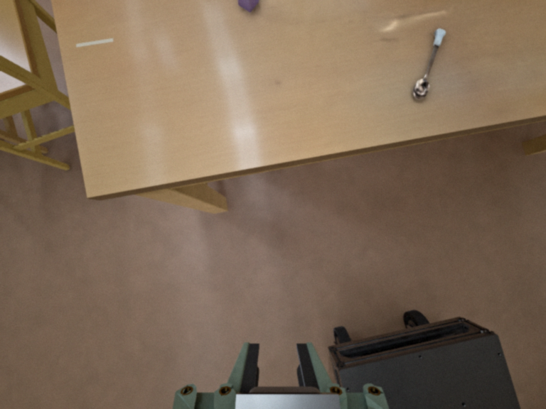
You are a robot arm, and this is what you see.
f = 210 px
What is the depth value of the silver spoon seen at (x=423, y=84) in centimeters?
Answer:
I'd say 38.3 cm.
what is distance of the point at (x=38, y=93) to the camera
(in centimeters)
Answer:
Somewhere near 70.4 cm.
Which is farther out, the point at (x=323, y=384) or the point at (x=367, y=368)?
Answer:
The more distant is the point at (x=367, y=368).
Depth of the point at (x=500, y=378) from the viewer in centimeters?
Answer:
It's roughly 67.4 cm from the lens.
Let me know the depth of the point at (x=302, y=368). (in centimeters)
Answer:
The depth is 13.5 cm.
Depth of the point at (x=340, y=342) from the viewer in centimeters?
Answer:
That's 89.9 cm.
what's the real distance the point at (x=500, y=378) to the silver spoon seen at (x=423, y=84)
(in centimeters)
Answer:
About 93.4 cm apart.
